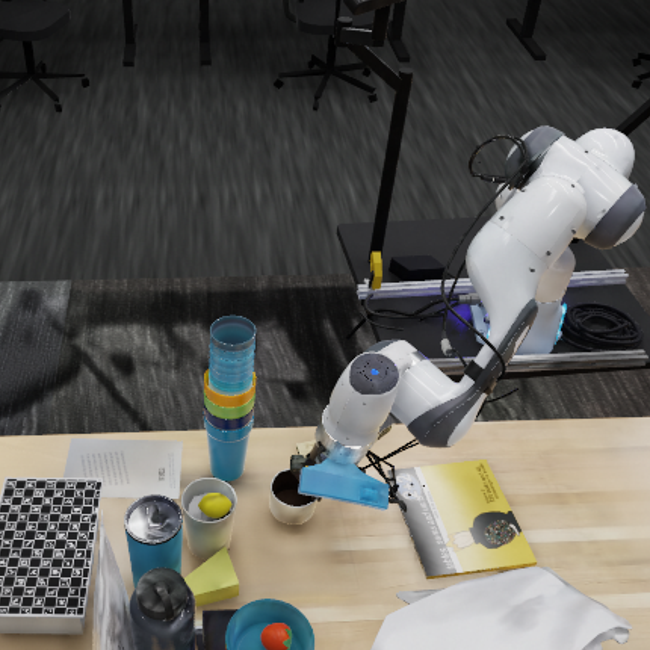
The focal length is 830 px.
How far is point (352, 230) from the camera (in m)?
2.086
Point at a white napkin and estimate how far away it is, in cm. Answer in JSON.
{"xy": [492, 622], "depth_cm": 118.9}
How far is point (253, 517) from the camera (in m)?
1.455
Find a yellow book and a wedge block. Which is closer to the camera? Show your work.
Yellow book: at (460, 502), depth ≈ 147.5 cm
Wedge block: at (218, 582), depth ≈ 131.6 cm
Compare the depths: 131.6 < 147.5
Closer to the camera: wedge block
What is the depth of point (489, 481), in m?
1.511
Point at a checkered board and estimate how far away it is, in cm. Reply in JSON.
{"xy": [50, 550], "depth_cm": 127.8}
